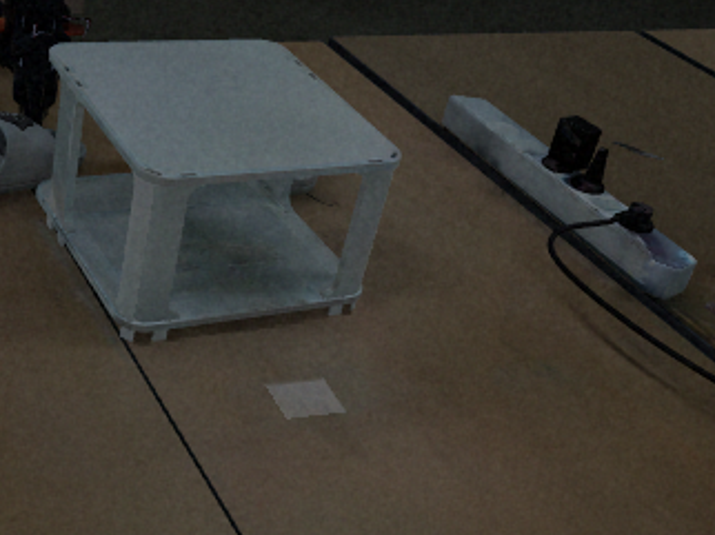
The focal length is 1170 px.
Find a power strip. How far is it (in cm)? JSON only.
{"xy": [658, 278], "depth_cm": 116.6}
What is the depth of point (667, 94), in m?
1.677
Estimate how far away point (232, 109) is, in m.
1.027
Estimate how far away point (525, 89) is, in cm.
161.1
